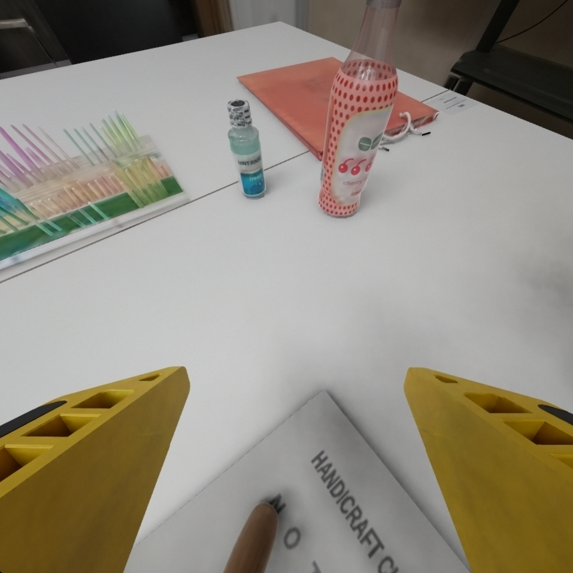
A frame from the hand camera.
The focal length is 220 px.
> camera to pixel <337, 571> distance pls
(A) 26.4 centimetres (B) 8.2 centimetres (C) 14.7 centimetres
C
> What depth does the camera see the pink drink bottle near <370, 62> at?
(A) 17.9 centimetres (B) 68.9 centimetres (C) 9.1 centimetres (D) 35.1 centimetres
A
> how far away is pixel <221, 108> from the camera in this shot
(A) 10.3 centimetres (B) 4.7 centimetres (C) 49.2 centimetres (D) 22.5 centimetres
C
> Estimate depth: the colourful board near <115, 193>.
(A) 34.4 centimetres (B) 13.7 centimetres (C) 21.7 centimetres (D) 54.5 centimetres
A
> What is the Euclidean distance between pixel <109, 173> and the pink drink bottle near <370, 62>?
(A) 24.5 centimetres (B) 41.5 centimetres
B
